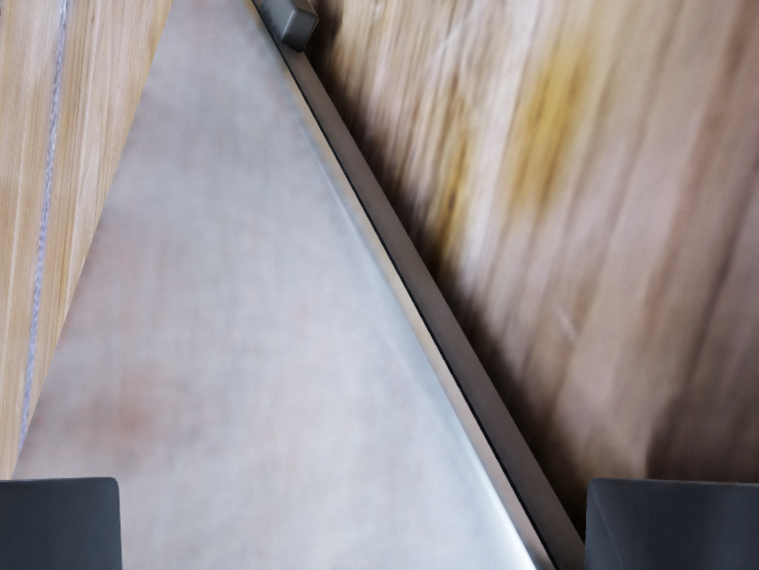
### How big a vertical shift, in the gripper's frame, aims the gripper at pixel (686, 326)?
2.5 centimetres up

### Are the gripper and pixel (440, 353) aligned to within 1 centimetre? Reply YES or NO.
NO

### depth of pixel (686, 326)
8.4 centimetres

### Can you see if pixel (686, 326) is left of the fingertips? Reply YES or NO.
NO

### how far ahead along the gripper direction is pixel (440, 353)
2.0 centimetres

### Looking down from my wrist, is pixel (447, 520) off to my left? Reply YES or NO.
NO

### Tell me how much farther the gripper must advance to line up with pixel (447, 520).
0.8 centimetres

